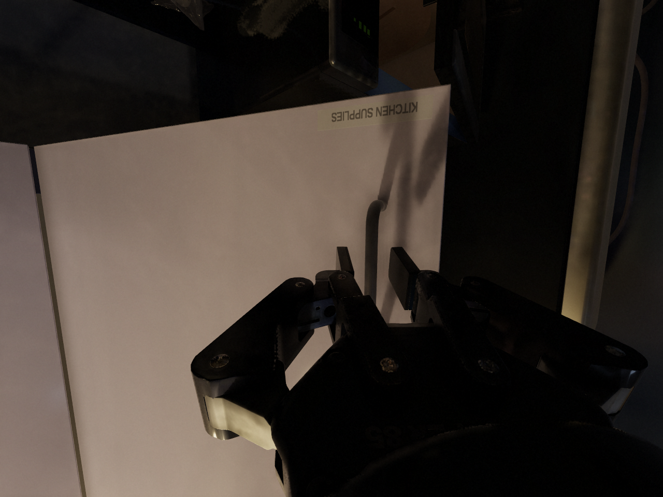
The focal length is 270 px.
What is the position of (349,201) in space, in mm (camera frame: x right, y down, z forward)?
(13, -34, 196)

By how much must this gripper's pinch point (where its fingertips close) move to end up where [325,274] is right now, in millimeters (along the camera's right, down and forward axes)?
(-26, 6, -34)

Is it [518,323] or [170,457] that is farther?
[170,457]

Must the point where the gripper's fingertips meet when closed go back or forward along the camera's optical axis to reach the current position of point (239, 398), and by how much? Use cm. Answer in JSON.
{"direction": "back", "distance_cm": 9.7}

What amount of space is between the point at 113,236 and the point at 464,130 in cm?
72.3

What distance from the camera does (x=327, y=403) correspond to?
0.224 ft

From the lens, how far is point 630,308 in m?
1.297

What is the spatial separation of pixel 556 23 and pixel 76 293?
1151mm

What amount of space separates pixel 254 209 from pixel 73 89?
66.6 centimetres

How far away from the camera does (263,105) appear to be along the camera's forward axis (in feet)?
1.651

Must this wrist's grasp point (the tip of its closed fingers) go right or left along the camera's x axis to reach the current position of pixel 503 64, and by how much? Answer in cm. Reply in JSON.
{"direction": "right", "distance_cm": 47.0}

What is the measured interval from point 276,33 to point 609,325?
73.47 inches

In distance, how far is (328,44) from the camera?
363 millimetres

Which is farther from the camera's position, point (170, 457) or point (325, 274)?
point (170, 457)

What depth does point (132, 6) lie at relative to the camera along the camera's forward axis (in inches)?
24.32

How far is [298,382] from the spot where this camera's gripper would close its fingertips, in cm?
10.5

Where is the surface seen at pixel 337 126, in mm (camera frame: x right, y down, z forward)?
(5, -86, 192)

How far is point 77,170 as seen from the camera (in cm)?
31.1

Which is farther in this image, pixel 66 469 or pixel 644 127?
pixel 644 127

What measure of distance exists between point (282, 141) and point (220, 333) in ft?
0.604

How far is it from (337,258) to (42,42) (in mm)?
805

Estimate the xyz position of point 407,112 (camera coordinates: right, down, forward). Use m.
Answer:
(0.048, -0.086, 0.174)

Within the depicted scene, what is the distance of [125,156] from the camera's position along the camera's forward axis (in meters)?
0.278

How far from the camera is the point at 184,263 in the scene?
0.877ft

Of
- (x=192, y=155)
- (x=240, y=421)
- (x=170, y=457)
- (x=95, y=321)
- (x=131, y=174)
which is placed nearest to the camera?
(x=240, y=421)

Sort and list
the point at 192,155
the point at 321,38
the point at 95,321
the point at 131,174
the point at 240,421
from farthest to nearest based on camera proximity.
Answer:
the point at 321,38, the point at 95,321, the point at 131,174, the point at 192,155, the point at 240,421

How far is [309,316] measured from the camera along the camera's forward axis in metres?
0.118
